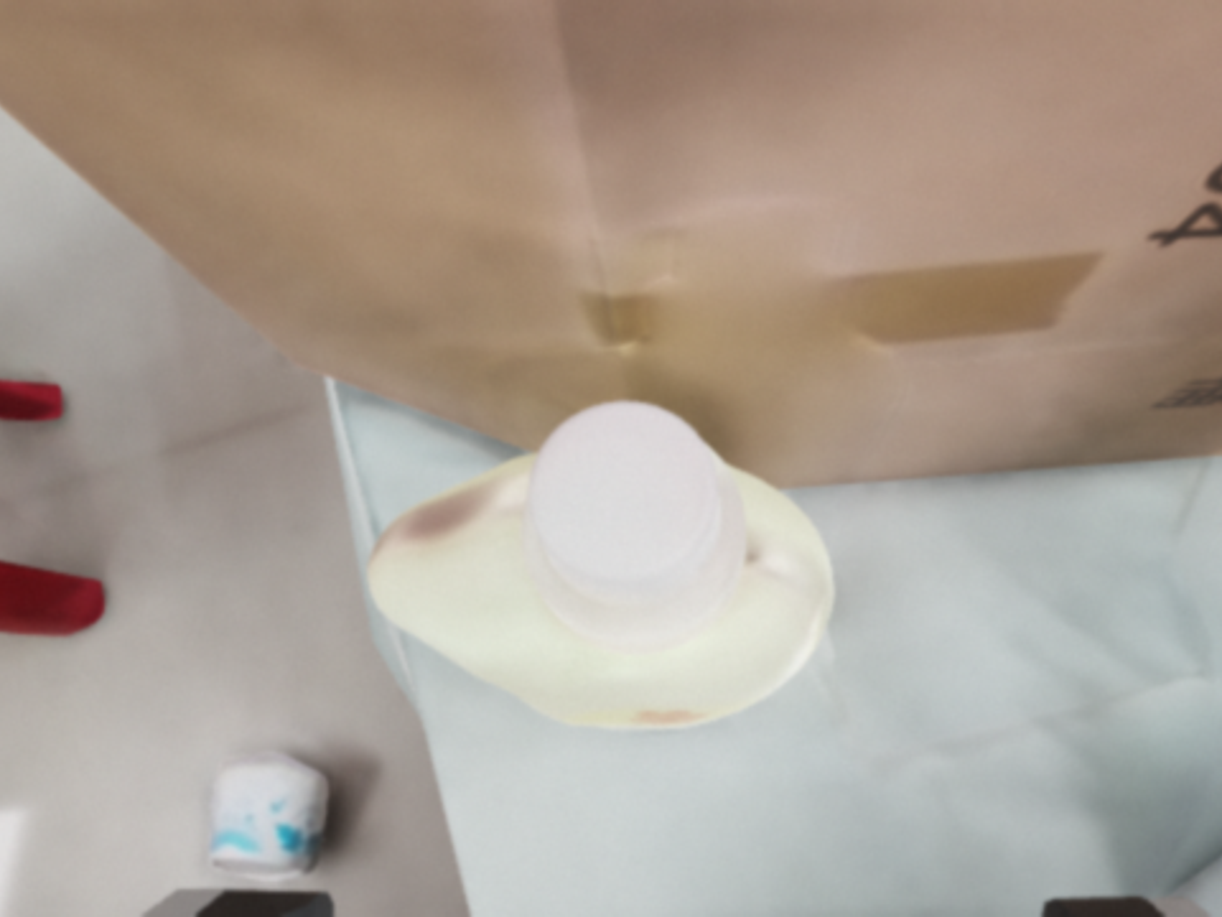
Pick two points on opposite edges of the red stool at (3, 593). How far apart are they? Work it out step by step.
Actual size ≈ 7.5 cm
Opposite edges: (0, 631), (6, 563)
Size in the image = √((6 − 0)² + (631 − 563)²) = 68 px
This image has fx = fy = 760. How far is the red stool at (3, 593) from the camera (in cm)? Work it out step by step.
Distance = focal length × actual size / size in the image = 760 × 7.5 / 68 = 83.8 cm
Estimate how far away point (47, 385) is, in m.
0.976
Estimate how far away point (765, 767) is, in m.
0.406
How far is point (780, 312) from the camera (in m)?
0.244
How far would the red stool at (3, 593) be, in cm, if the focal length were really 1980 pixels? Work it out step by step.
Distance = focal length × actual size / size in the image = 1980 × 7.5 / 68 = 218.4 cm
